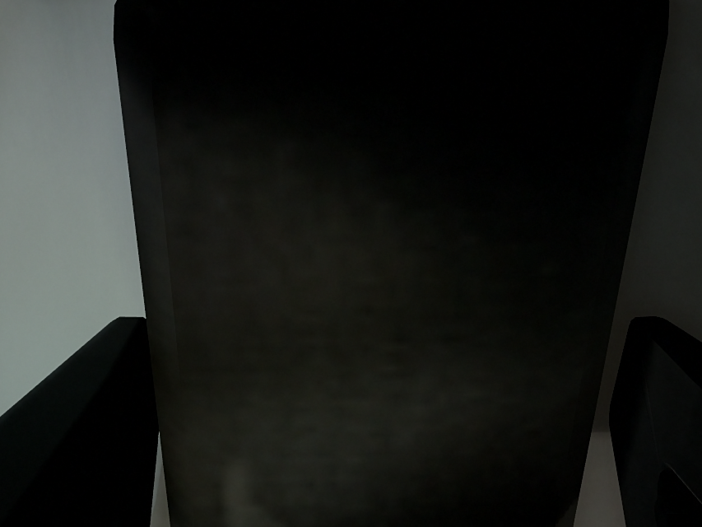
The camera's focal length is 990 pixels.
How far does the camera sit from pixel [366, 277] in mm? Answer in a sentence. Seen from the camera, pixel [366, 277] lies at a depth of 83mm.
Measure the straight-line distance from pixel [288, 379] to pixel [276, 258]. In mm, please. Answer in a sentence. Going straight from pixel [288, 379] to pixel [276, 258] covers 13mm.
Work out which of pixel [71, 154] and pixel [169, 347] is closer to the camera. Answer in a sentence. Comparing pixel [71, 154] and pixel [169, 347], the smaller distance from the camera belongs to pixel [169, 347].
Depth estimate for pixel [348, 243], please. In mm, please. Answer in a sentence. Pixel [348, 243] appears at a camera distance of 81mm.
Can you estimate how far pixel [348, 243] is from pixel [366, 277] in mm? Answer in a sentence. Measured point to point, pixel [366, 277] and pixel [348, 243] are 4mm apart.
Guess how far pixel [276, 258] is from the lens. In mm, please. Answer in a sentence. As far as I can tell, pixel [276, 258] is 82mm from the camera.
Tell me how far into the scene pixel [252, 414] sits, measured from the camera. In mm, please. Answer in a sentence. Looking through the camera, pixel [252, 414] is about 90mm away.
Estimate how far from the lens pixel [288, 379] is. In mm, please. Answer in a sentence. From the viewpoint of this photo, pixel [288, 379] is 88mm away.
